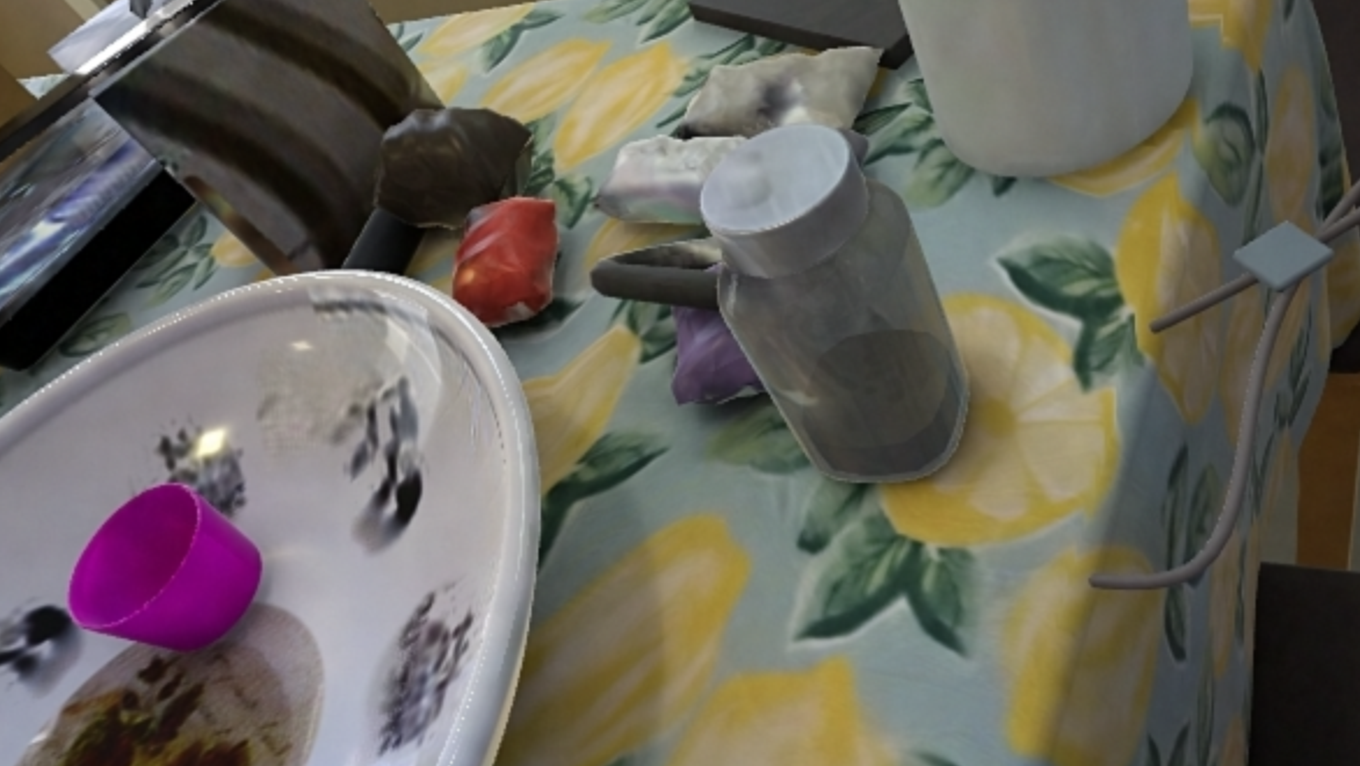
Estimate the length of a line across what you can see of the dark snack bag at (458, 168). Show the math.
Real size ≈ 6.9 cm
Opposite edges: (376, 168), (530, 168)
Size in pixels = 530 - 376 = 154 px
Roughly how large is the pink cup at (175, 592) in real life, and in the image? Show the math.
Real size ≈ 6.1 cm
Opposite edges: (102, 526), (224, 635)
Size in pixels = sqrt((224 - 102)^2 + (635 - 526)^2) = 164 px
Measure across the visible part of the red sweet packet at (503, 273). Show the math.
Real size ≈ 5.7 cm
Opposite edges: (497, 327), (513, 197)
Size in pixels = sqrt((513 - 497)^2 + (327 - 197)^2) = 131 px
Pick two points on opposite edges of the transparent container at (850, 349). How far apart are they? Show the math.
Real size ≈ 5.5 cm
Opposite edges: (769, 394), (940, 301)
Size in pixels = sqrt((940 - 769)^2 + (394 - 301)^2) = 195 px
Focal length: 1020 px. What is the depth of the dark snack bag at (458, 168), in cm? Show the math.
Distance from the camera = focal length * real size / size in pixels = 1020 * 6.9 / 154 = 45.7 cm
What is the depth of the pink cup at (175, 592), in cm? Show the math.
Distance from the camera = focal length * real size / size in pixels = 1020 * 6.1 / 164 = 37.9 cm
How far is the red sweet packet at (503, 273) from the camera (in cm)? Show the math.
Distance from the camera = focal length * real size / size in pixels = 1020 * 5.7 / 131 = 44.4 cm
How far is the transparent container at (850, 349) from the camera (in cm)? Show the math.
Distance from the camera = focal length * real size / size in pixels = 1020 * 5.5 / 195 = 28.8 cm
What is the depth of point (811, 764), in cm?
27.0
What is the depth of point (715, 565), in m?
0.32
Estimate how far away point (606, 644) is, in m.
0.32
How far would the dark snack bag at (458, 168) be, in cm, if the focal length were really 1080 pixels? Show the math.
Distance from the camera = focal length * real size / size in pixels = 1080 * 6.9 / 154 = 48.4 cm
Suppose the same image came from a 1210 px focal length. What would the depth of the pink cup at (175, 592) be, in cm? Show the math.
Distance from the camera = focal length * real size / size in pixels = 1210 * 6.1 / 164 = 45.0 cm
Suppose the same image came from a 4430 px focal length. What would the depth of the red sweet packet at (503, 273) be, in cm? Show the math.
Distance from the camera = focal length * real size / size in pixels = 4430 * 5.7 / 131 = 192.8 cm
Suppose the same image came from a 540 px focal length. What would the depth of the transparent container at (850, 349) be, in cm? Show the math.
Distance from the camera = focal length * real size / size in pixels = 540 * 5.5 / 195 = 15.2 cm
